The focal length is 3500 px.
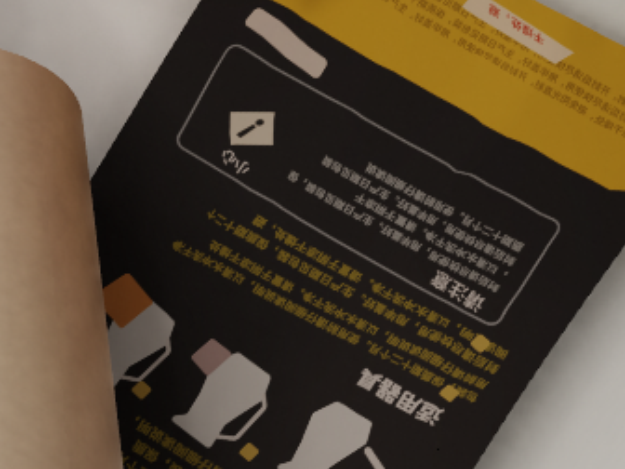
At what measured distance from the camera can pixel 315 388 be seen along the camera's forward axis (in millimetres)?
629

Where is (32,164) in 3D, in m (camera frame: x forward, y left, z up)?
(0.597, 0.048, 0.012)

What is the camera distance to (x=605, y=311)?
2.098ft

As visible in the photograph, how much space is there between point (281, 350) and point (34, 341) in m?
0.070

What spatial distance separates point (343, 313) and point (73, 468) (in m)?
0.084

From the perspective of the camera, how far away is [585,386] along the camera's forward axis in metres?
0.635

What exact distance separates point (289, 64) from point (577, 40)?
5.3cm

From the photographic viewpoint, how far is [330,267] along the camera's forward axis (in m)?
0.638

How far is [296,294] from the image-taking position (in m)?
0.637

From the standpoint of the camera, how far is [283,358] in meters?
0.632

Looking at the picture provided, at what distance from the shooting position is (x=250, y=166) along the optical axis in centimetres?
64.5

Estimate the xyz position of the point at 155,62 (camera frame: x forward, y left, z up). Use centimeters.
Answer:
(65.9, 3.0, 3.2)

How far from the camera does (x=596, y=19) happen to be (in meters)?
0.660

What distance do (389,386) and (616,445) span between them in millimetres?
42

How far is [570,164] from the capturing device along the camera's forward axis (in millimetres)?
640

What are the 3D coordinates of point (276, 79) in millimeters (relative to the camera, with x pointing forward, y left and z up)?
(650, 7, 29)
